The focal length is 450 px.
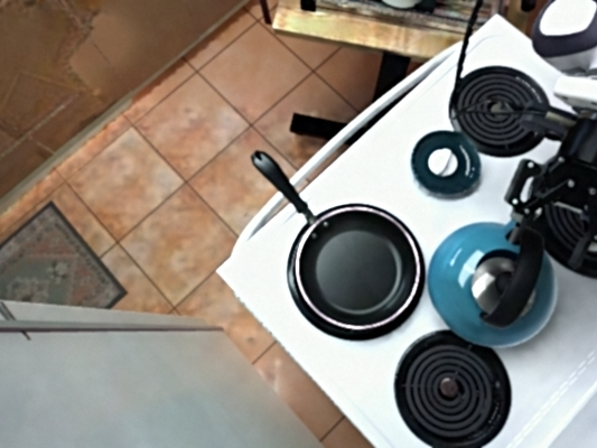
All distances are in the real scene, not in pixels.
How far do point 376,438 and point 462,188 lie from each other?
1.485 feet

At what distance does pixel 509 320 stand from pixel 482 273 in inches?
3.37

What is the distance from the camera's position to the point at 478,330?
2.249ft

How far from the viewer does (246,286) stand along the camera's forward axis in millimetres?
804

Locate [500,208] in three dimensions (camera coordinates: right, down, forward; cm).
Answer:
(36.7, -2.8, 80.8)

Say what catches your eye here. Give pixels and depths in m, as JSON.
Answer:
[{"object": "small dark teal dish", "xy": [463, 152], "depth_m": 0.833}, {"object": "black frying pan", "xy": [371, 283], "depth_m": 0.779}, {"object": "white knob", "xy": [438, 165], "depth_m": 0.822}, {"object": "blue kettle", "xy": [457, 249], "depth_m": 0.709}, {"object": "oven door handle", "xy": [381, 104], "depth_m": 0.951}]

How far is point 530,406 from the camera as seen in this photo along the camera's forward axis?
28.61 inches

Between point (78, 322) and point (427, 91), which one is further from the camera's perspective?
point (427, 91)

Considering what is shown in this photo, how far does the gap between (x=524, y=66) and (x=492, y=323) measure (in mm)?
539

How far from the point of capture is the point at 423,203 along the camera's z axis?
0.821 metres

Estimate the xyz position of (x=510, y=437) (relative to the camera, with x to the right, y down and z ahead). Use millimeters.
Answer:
(343, 345, 718)

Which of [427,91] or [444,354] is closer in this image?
[444,354]

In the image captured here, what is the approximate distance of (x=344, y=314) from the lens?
765 millimetres

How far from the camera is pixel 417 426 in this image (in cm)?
72.8

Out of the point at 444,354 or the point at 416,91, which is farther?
the point at 416,91

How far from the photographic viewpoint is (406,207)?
82.1cm

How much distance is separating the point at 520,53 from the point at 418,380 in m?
0.660

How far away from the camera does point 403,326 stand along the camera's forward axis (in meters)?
0.771
